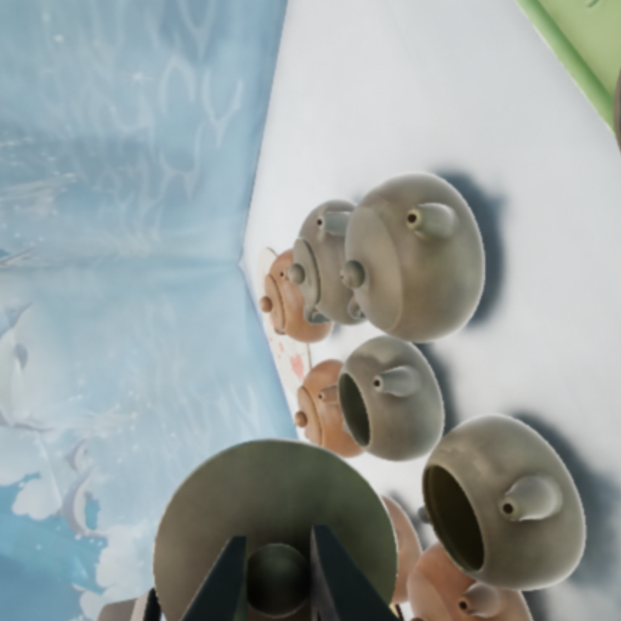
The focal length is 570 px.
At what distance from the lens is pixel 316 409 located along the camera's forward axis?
0.429m

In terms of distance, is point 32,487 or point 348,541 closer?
point 348,541

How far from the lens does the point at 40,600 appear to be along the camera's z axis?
1.921 ft

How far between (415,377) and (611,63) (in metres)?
0.173

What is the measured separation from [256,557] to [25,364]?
60.5 centimetres

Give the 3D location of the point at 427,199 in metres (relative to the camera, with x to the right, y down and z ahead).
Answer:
(0.049, -0.046, 0.247)

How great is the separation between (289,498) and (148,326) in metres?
0.613

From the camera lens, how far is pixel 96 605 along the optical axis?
60.2cm

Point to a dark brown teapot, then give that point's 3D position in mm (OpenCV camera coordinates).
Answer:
(451, 259), at (58, -20, 240)

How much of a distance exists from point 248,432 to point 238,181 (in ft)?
1.004

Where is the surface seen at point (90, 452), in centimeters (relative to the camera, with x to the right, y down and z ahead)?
(-25.0, 16.3, 62.9)

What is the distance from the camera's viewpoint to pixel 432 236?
237mm

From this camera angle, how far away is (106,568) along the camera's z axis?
0.613m

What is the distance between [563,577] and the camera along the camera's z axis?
0.226 m

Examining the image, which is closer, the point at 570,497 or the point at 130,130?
the point at 570,497

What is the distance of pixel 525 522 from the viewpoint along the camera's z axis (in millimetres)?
216

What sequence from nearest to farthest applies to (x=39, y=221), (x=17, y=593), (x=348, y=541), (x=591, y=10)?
(x=348, y=541) < (x=591, y=10) < (x=39, y=221) < (x=17, y=593)

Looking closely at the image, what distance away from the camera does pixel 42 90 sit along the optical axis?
1.342 ft
